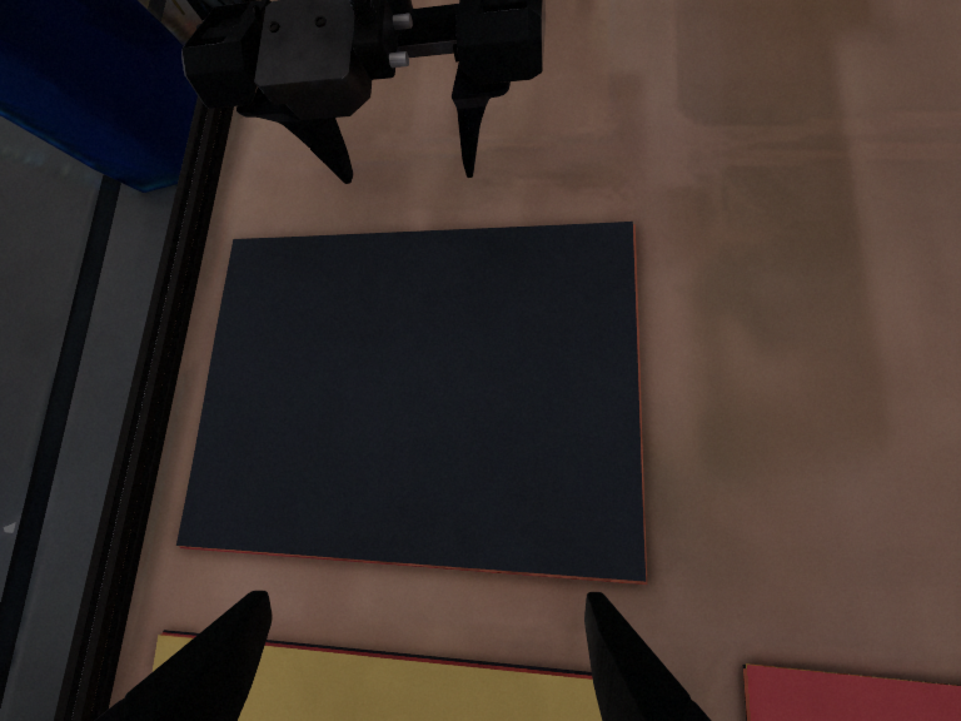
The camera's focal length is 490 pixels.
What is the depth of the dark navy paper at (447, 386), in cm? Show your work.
Actual span: about 30.4 cm
Opposite edges: (209, 369), (639, 401)
Span in pixels = sqrt((639 - 209)^2 + (401 - 369)^2) = 431 px
Depth = focal length * actual span / span in pixels = 490 * 30.4 / 431 = 34.6 cm
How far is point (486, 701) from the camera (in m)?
0.28
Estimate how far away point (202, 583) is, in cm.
32.6
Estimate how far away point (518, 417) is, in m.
0.31
